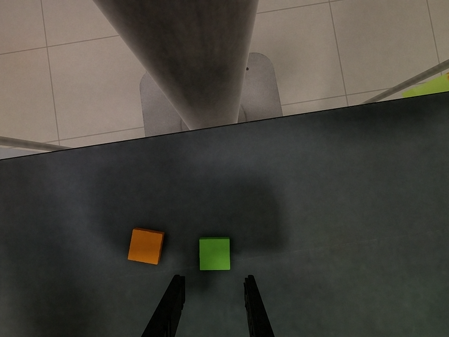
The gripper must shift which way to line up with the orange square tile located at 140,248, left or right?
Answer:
left
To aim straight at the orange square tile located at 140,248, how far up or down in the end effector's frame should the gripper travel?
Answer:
up 0.8cm
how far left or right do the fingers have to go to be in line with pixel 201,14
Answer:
left 1.0cm
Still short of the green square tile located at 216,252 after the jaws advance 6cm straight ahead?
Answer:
no
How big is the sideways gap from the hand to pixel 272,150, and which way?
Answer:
right 5.0cm
